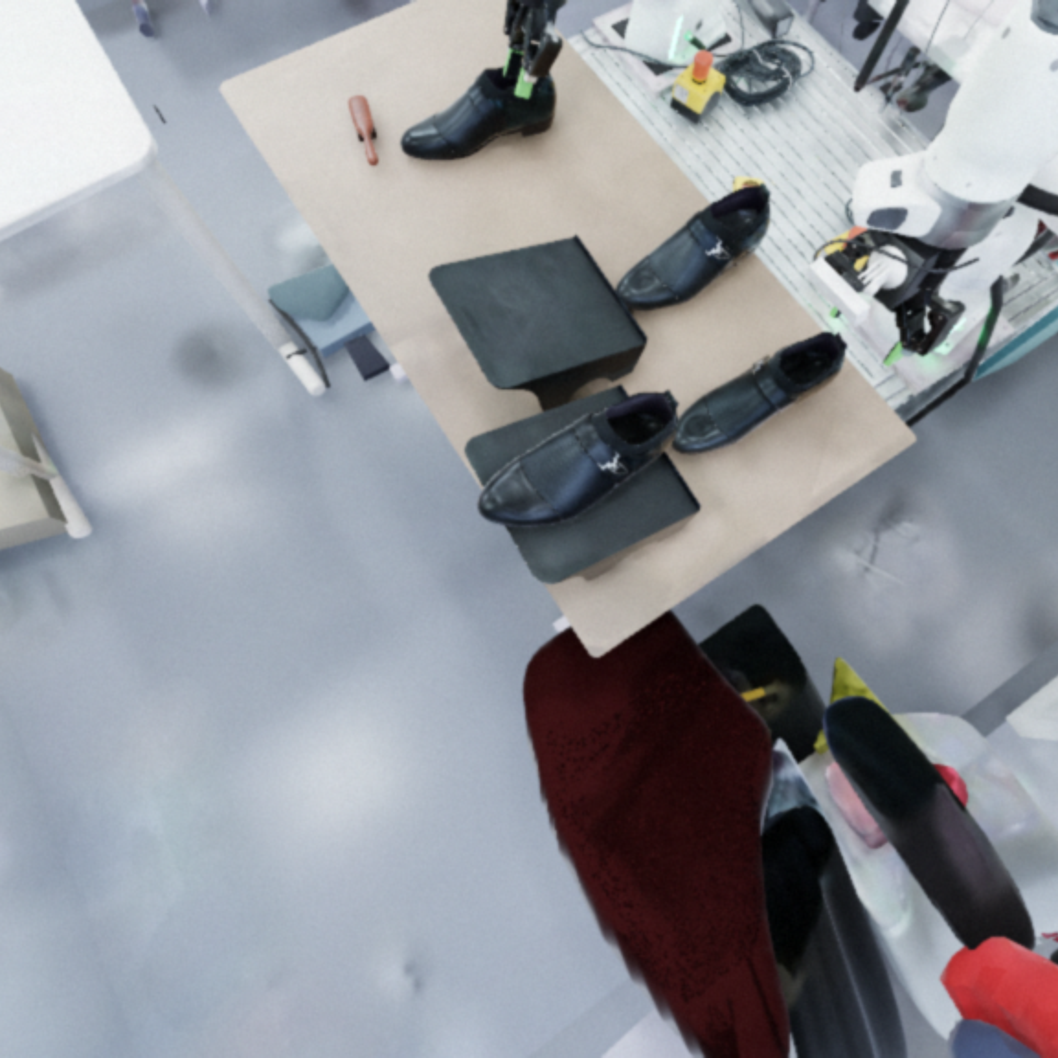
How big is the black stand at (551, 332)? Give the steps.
Physical size ~ 22.5 cm
Endpoints: (504, 251), (582, 385)
Size in the image = sqrt((582 - 504)**2 + (385 - 251)**2) = 155 px
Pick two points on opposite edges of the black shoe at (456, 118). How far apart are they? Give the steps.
Physical size ~ 26.4 cm
Endpoints: (402, 136), (554, 88)
Size in the image = sqrt((554 - 402)**2 + (136 - 88)**2) = 159 px
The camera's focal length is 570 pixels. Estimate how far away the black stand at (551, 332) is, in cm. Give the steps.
Distance = focal length * physical size / size in the image = 570 * 22.5 / 155 = 82.7 cm
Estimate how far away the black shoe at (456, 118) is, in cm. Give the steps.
Distance = focal length * physical size / size in the image = 570 * 26.4 / 159 = 94.6 cm
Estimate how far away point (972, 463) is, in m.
1.824
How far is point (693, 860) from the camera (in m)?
0.797
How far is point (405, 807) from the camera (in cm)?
151.4
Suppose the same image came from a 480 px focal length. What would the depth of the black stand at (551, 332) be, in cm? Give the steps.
Distance = focal length * physical size / size in the image = 480 * 22.5 / 155 = 69.7 cm
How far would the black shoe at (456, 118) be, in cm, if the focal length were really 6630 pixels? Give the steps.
Distance = focal length * physical size / size in the image = 6630 * 26.4 / 159 = 1100.8 cm
